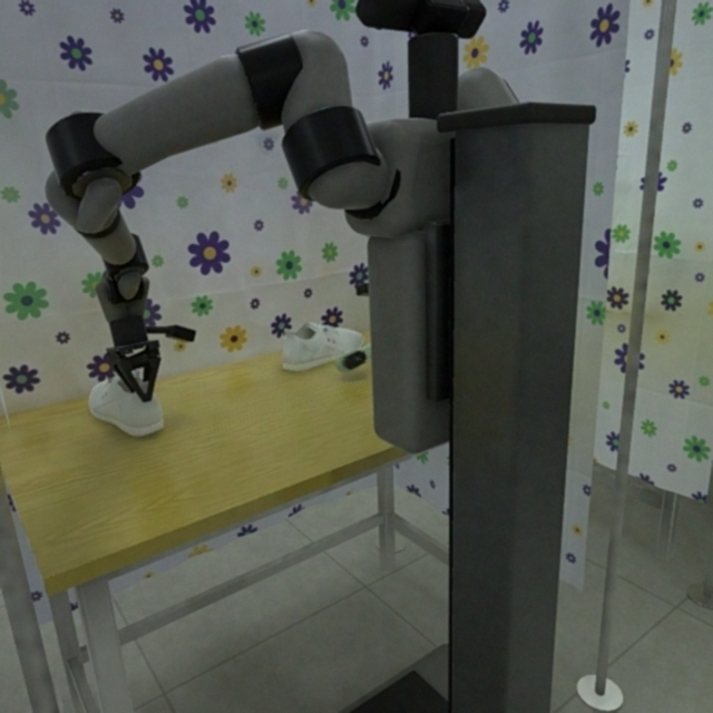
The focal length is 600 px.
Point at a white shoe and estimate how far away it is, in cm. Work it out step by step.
Pixel: (318, 344)
Endpoints: (315, 323), (326, 363)
Size in pixels = √((326 − 315)² + (363 − 323)²) = 41 px
Real size ≈ 9.6 cm
Depth = focal length × real size / size in pixels = 600 × 9.6 / 41 = 140.5 cm
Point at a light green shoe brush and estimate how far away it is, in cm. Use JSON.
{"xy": [349, 364], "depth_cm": 125.8}
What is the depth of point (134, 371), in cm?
110.7
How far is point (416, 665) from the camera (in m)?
1.240
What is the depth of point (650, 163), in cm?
102.4
